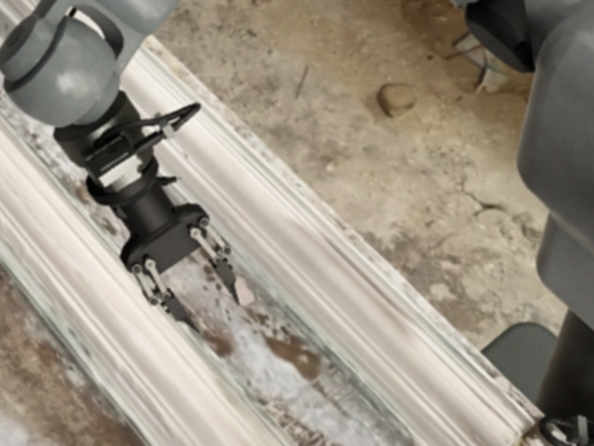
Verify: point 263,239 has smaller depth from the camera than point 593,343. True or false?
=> false
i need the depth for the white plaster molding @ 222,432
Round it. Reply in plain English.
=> Somewhere near 1.3m.
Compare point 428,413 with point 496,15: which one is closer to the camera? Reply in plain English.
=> I'd say point 496,15.
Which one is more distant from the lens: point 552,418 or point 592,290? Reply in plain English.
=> It would be point 592,290.
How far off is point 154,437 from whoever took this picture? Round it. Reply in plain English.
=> The depth is 1.3m.
